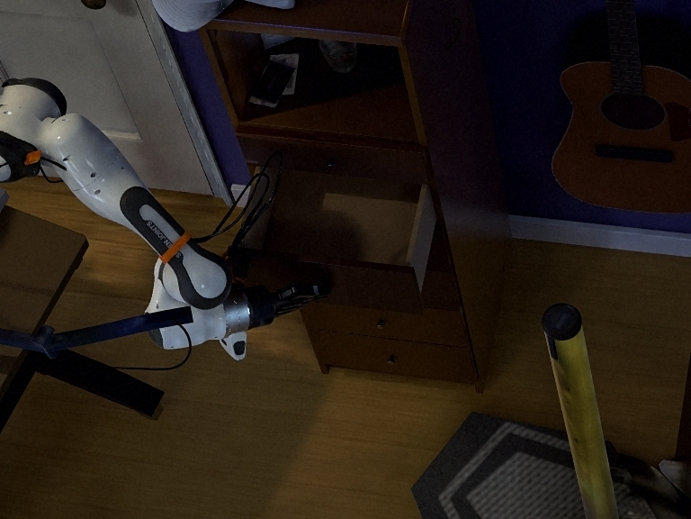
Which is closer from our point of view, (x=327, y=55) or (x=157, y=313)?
(x=157, y=313)

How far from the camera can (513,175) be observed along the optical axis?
204.59 inches

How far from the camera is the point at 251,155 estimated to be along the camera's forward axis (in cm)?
443.4

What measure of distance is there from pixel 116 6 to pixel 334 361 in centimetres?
93.0

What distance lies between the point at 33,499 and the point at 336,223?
115.7cm

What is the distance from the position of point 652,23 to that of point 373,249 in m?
0.685

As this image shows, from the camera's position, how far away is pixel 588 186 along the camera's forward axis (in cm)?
481.5

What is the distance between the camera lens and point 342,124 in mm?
4330

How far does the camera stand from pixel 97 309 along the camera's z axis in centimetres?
549.4

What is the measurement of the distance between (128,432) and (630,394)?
1122mm

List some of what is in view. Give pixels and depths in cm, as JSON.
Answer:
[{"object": "flat overlapping rectangles", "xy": [273, 77], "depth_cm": 439.2}, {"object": "barrier post", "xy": [601, 489], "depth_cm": 479.5}, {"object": "cabinet bottom drawer", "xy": [372, 358], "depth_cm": 516.6}]

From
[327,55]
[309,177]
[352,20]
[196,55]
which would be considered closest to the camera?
[352,20]

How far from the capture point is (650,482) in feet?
16.641

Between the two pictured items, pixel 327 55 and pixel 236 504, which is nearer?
pixel 327 55

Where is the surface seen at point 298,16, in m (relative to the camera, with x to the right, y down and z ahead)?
(-0.079, -0.407, 3.993)

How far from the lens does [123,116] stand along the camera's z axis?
17.548ft

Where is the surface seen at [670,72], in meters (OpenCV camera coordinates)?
(0.606, -0.348, 4.432)

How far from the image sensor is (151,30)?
16.217 ft
